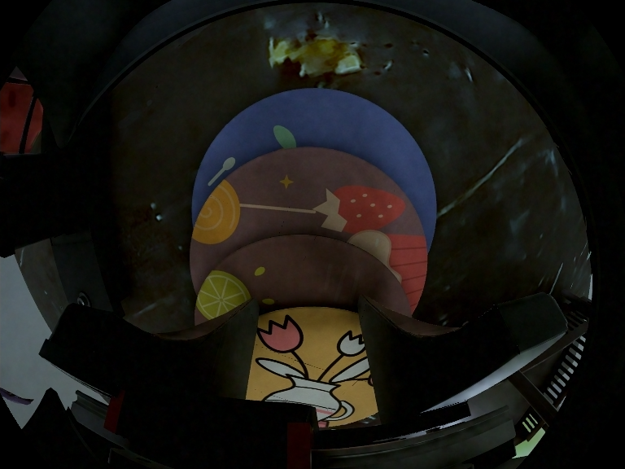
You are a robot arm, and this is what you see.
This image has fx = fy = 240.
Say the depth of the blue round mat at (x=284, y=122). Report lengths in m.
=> About 0.130m.
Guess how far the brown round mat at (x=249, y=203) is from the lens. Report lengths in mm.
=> About 137mm.
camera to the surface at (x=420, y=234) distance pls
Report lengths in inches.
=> About 5.6in.
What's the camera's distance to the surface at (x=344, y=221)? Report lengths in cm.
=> About 14.0cm.
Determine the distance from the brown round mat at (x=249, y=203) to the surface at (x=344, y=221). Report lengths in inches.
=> About 2.2in.
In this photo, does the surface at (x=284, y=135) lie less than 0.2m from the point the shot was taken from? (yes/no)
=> Yes.
